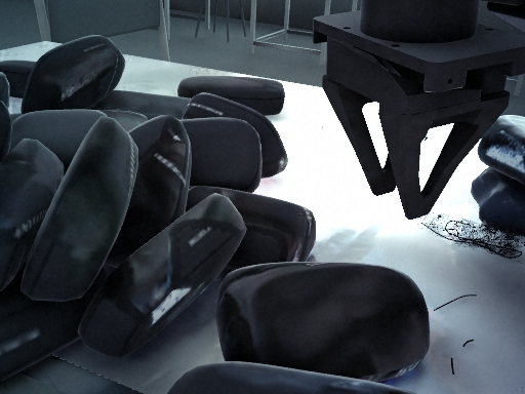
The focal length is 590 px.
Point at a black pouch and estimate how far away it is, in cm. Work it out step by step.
Pixel: (185, 263)
Edge pixels: (85, 345), (238, 211)
Size in the image = sqrt((238 - 85)^2 + (345 - 211)^2) = 203 px
Real size ≈ 12.7 cm
Distance from the camera = focal length * real size / size in the image = 590 * 12.7 / 203 = 36.9 cm
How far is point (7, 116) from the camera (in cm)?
34.4
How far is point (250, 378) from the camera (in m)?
0.286
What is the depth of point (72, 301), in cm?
34.7
